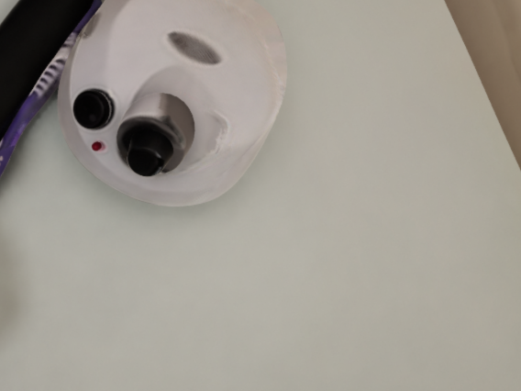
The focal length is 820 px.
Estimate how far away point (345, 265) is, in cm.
54.7
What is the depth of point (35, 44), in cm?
53.0
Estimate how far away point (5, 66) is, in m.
0.521
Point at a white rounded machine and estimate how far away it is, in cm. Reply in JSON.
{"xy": [185, 135], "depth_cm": 46.1}
